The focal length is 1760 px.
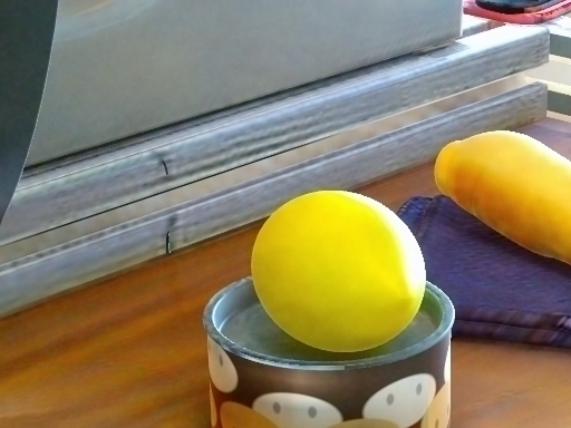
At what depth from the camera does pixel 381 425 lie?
0.441 metres

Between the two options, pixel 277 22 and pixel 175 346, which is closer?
pixel 175 346

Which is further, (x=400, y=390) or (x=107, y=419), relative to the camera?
(x=107, y=419)

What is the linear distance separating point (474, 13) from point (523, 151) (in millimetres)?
174

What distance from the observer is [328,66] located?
628 millimetres

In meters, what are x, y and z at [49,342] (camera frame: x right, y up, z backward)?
(-0.071, -0.039, -0.527)

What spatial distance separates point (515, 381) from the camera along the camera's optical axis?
1.622ft

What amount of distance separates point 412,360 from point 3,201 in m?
0.202

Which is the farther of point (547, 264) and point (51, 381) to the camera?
point (547, 264)

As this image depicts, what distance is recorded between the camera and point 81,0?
0.557 m

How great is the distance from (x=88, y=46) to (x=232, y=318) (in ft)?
0.392

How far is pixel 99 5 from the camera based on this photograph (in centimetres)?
55.5

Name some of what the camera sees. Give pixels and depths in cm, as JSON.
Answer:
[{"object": "yellow lemon", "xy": [335, 268], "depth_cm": 43.0}, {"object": "elongated toy food", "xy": [515, 192], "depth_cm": 54.4}]

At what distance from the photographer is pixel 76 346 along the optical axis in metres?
0.524

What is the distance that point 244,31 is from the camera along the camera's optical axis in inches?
23.46

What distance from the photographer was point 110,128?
0.565m

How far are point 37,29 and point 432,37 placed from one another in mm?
447

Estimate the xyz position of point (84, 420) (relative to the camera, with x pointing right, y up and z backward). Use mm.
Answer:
(-55, -56, -479)
